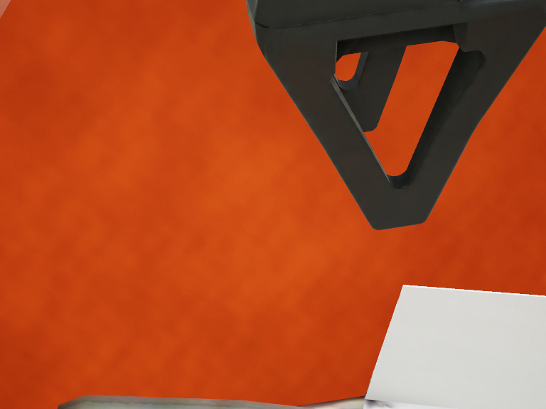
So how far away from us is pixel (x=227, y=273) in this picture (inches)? 21.8 in
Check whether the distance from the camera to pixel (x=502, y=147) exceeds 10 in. Yes
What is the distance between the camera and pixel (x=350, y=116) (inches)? 13.3 in
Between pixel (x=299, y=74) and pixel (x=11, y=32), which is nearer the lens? Pixel (x=299, y=74)
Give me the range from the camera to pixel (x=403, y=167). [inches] 22.3 in
